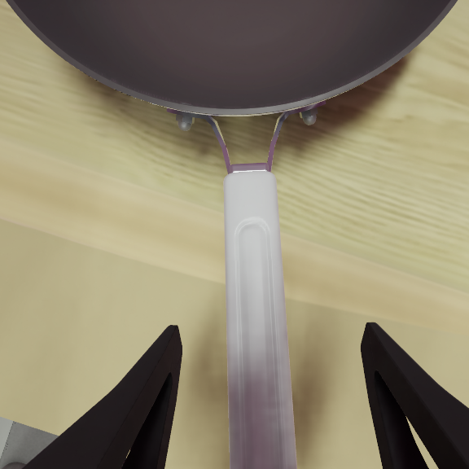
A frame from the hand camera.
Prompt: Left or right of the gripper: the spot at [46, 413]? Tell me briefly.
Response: Left for the spot at [46, 413].

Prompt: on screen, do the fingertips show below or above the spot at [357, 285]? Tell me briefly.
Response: The fingertips appear below the spot at [357, 285] in the camera image.

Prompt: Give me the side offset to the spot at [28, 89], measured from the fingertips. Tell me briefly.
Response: Looks like 19.9 centimeters left.

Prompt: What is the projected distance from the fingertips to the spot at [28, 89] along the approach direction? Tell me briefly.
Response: 22.9 centimeters forward.

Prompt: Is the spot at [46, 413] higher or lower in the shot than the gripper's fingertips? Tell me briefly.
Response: In the shot, the spot at [46, 413] appears lower than the gripper's fingertips.

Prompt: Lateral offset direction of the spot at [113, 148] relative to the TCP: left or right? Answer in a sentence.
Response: I'm going with left.

